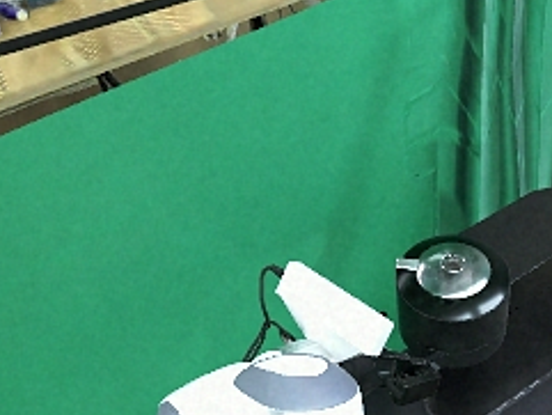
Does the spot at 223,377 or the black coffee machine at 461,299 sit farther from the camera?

the black coffee machine at 461,299

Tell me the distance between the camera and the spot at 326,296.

approx. 71.4 cm

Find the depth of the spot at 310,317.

approx. 72.3 cm

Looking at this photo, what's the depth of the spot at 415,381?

approx. 74.4 cm

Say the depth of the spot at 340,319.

approx. 69.8 cm

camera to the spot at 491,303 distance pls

approx. 81.3 cm

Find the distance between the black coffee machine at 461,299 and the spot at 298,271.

approx. 20.8 cm

